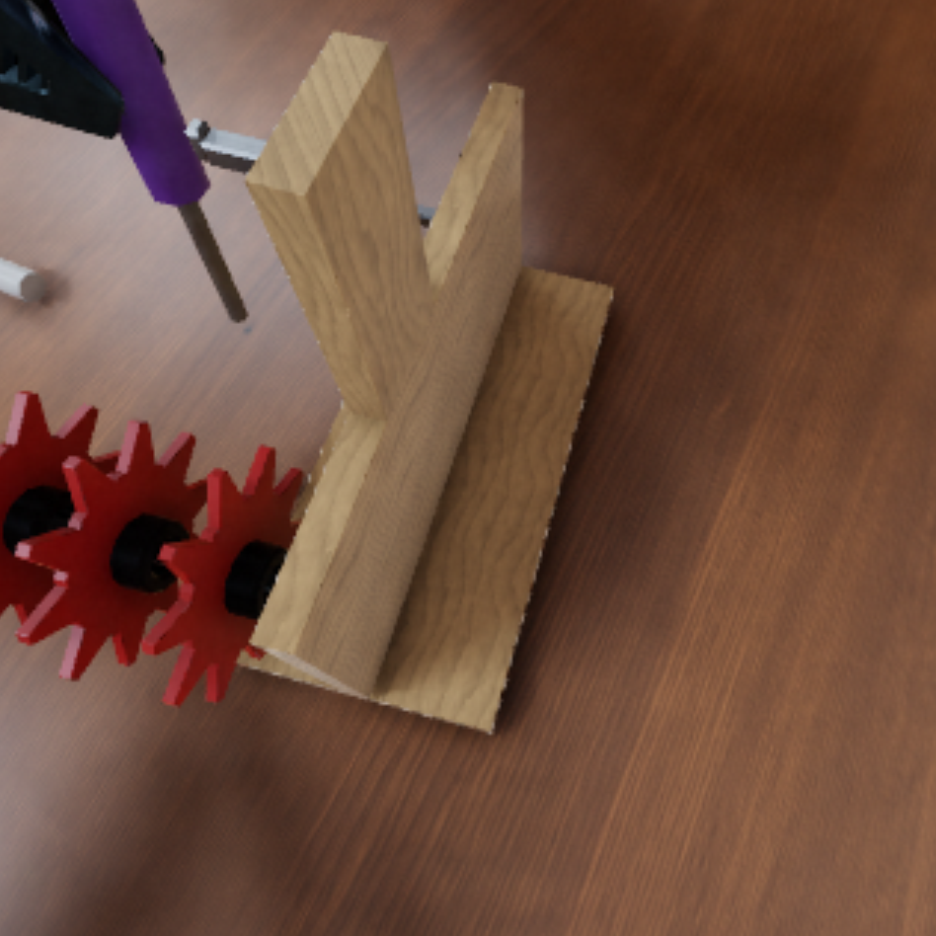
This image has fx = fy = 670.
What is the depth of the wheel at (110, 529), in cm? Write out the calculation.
Physical span ≈ 7.9 cm
Opposite edges: (66, 677), (143, 421)
Apparent span = √((143 − 66)² + (677 − 421)²) = 267 px
Distance from the camera = focal length × physical span / apparent span = 670 × 7.9 / 267 = 19.8 cm
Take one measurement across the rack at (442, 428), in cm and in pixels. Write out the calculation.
Physical span ≈ 21.3 cm
Opposite edges: (381, 41), (449, 722)
Apparent span = √((449 − 381)² + (722 − 41)²) = 684 px
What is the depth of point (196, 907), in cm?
23.6
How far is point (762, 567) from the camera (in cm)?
29.5
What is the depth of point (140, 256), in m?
0.34
